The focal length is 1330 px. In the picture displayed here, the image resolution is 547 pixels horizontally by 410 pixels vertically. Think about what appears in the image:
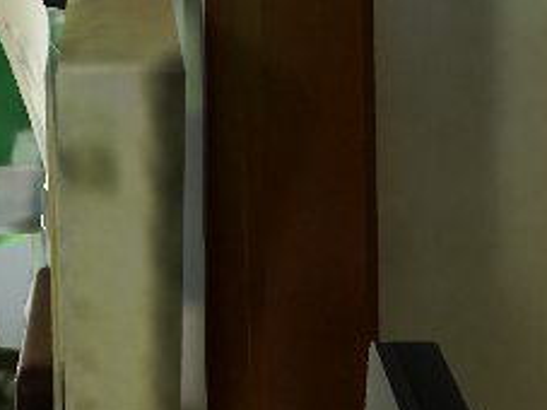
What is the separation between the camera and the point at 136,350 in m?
0.246

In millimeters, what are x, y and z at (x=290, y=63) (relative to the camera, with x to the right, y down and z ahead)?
(3, -29, 276)

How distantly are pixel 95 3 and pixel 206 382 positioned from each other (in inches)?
3.23

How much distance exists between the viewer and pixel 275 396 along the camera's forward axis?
0.272 m

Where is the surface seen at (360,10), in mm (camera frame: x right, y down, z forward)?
(18, -40, 278)

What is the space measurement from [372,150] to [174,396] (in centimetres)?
6.8

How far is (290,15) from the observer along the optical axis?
27.6 centimetres

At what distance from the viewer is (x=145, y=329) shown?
24.4 cm

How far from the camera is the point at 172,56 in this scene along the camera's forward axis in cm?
23.4

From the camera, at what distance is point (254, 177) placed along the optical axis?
0.276 metres

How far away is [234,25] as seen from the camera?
0.278 metres

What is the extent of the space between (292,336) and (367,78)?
0.056 metres

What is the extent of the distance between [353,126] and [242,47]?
0.093ft

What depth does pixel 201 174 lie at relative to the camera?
28.5 cm

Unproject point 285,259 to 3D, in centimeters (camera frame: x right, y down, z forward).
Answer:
(0.2, 1.1, 27.4)

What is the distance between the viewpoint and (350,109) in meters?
0.277
